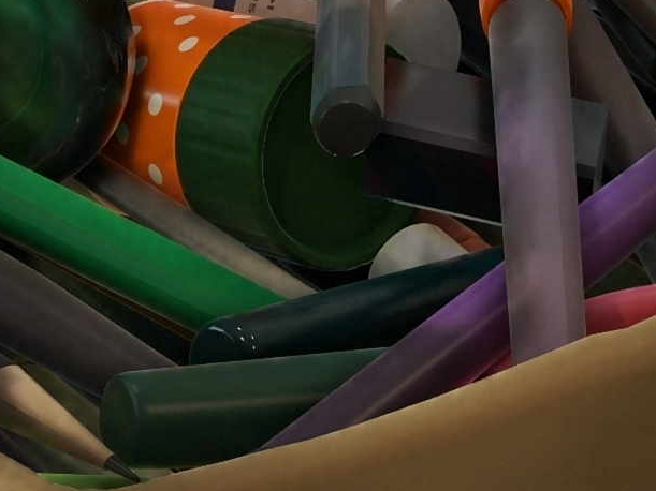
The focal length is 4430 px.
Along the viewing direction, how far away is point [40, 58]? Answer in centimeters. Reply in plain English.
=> About 51.9 centimetres from the camera.
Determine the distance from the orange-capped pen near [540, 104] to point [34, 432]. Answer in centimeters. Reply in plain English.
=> Roughly 6.6 centimetres in a straight line.
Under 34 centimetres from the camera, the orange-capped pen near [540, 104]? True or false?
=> False
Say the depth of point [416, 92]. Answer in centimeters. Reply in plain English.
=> 49.3 centimetres.
